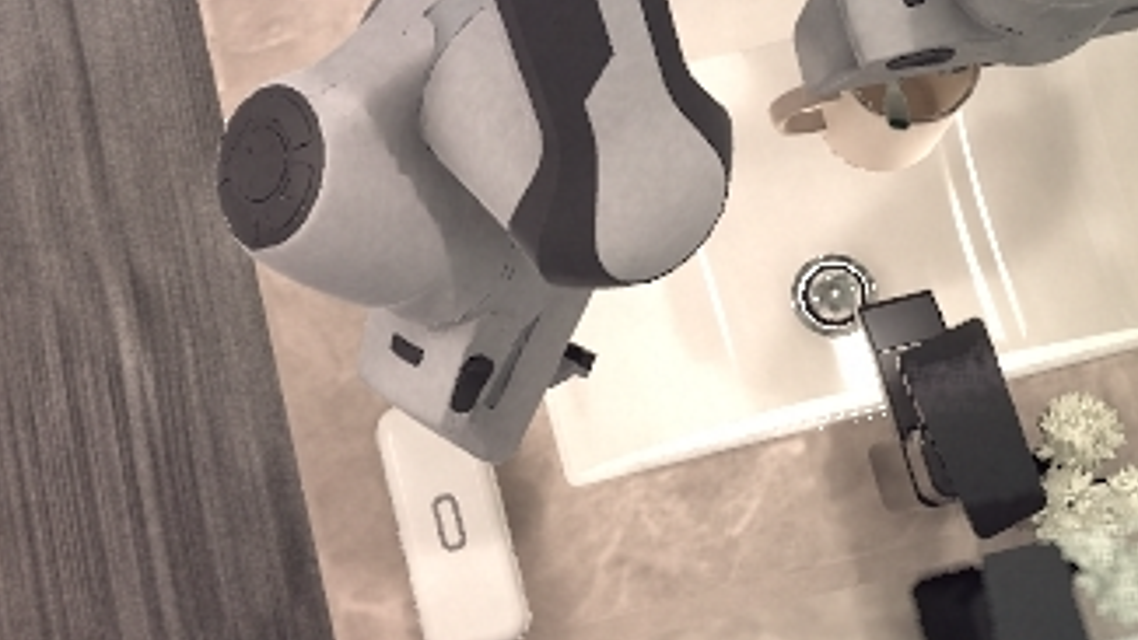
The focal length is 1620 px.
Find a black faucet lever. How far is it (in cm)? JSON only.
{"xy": [985, 421], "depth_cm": 85.7}
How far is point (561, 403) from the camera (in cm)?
106.1
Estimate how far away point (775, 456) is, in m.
1.026
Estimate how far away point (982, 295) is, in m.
1.161
